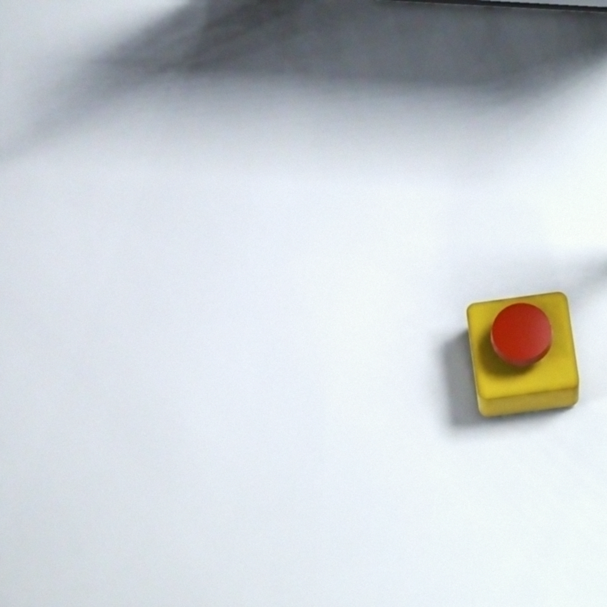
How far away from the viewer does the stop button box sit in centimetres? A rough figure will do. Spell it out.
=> one hundred seventy-nine centimetres
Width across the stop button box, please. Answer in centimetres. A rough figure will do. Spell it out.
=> seven centimetres
